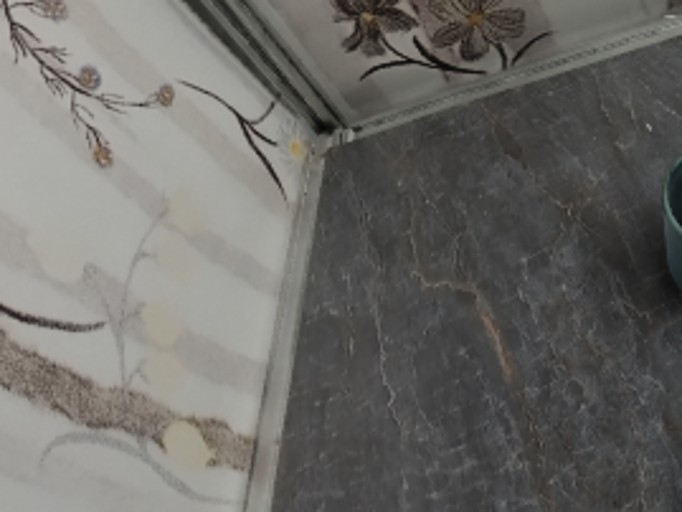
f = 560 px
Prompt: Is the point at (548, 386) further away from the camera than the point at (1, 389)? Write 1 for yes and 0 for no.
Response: 1

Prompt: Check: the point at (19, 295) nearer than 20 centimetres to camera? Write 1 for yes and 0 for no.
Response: 0

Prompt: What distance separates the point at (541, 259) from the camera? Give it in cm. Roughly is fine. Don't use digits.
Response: thirty-eight centimetres

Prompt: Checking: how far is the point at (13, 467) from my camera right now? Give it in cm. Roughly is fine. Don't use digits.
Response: twenty-eight centimetres

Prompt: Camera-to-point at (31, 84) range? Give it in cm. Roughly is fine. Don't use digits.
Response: thirty-five centimetres

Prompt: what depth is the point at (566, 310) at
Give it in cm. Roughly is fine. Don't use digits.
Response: thirty-six centimetres

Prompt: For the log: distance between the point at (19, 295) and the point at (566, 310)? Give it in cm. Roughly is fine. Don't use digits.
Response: thirty-five centimetres

